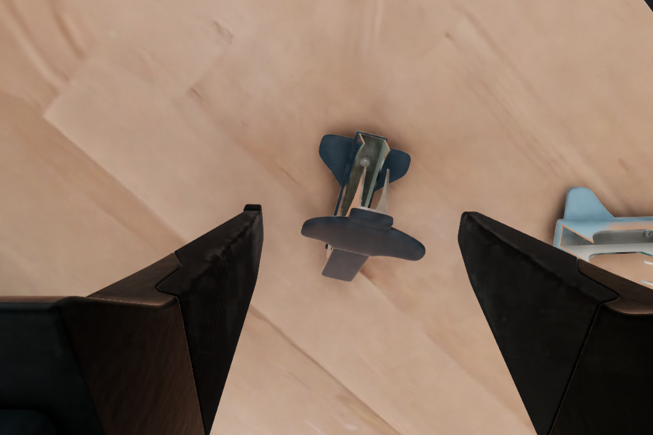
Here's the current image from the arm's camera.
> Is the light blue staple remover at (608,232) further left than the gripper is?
No.
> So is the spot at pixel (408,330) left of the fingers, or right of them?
Right.
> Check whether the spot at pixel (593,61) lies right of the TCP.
Yes.
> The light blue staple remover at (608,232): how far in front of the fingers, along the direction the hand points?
3.0 cm.
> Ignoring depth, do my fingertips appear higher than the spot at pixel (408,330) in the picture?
Yes.
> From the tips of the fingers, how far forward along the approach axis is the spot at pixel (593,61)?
4.7 cm.
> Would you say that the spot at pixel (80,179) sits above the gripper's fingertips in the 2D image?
Yes.
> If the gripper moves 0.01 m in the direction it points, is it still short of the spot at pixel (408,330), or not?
Yes.
